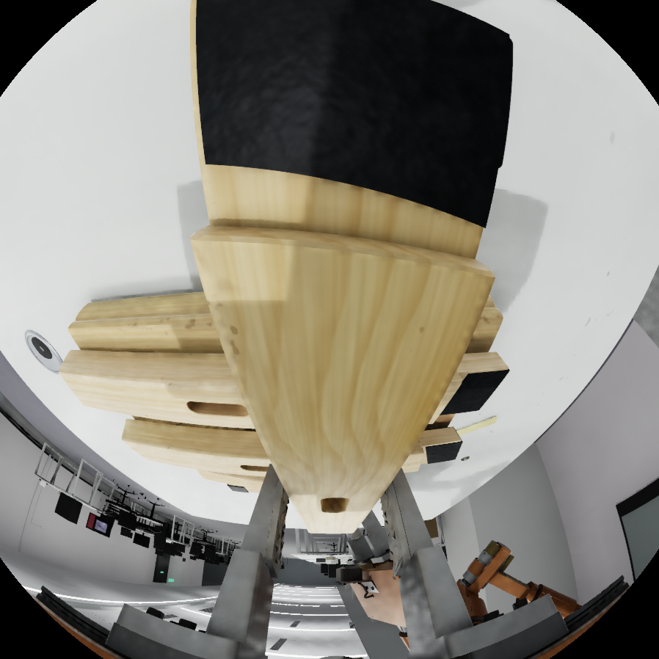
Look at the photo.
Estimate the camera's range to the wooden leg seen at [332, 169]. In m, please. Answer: about 0.024 metres
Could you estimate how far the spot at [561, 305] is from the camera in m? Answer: about 0.136 metres
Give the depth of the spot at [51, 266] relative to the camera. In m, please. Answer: about 0.109 metres
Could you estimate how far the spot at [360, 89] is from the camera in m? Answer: about 0.018 metres
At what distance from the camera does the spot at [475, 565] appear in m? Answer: about 0.368 metres
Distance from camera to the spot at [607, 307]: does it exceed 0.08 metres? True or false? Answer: true
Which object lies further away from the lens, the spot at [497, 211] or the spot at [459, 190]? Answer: the spot at [497, 211]
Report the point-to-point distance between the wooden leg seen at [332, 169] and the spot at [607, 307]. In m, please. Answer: about 0.244 metres
